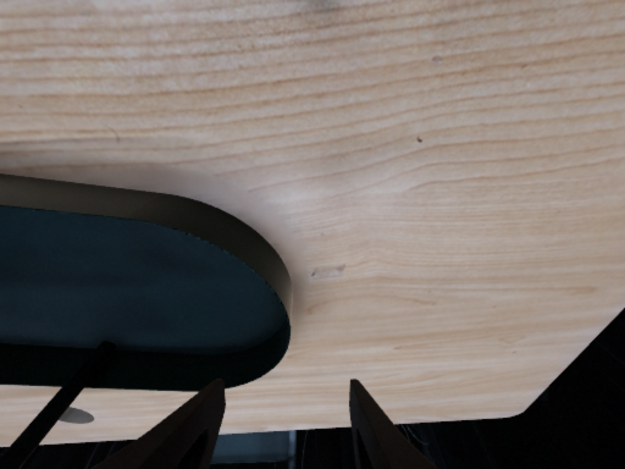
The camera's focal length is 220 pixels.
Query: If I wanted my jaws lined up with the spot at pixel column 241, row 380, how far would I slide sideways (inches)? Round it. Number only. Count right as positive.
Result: -2
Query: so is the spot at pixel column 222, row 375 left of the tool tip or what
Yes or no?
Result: yes
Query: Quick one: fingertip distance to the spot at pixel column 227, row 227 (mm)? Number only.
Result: 80
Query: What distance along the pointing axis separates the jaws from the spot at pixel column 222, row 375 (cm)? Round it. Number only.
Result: 8
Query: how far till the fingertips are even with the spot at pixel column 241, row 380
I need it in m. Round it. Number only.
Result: 0.07
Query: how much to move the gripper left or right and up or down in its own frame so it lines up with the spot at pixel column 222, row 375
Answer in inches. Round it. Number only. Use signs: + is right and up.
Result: -2, -3
